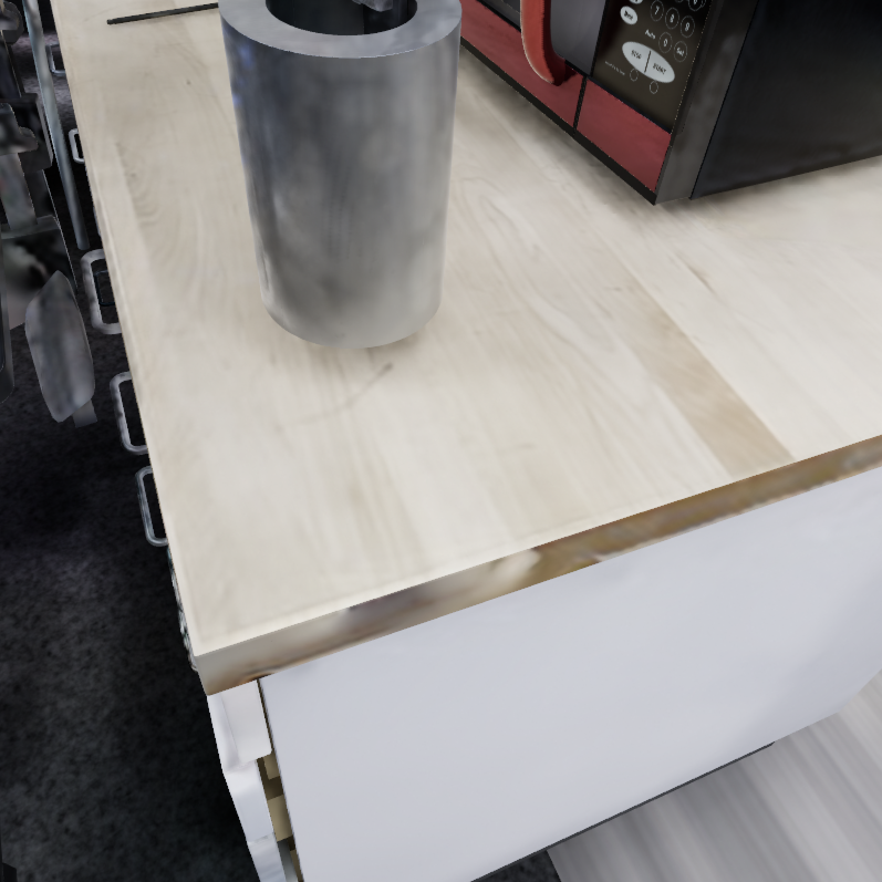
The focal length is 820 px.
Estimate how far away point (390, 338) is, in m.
0.427
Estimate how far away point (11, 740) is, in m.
1.135
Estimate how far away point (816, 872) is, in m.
1.108
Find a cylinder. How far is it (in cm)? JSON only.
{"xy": [372, 118], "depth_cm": 33.2}
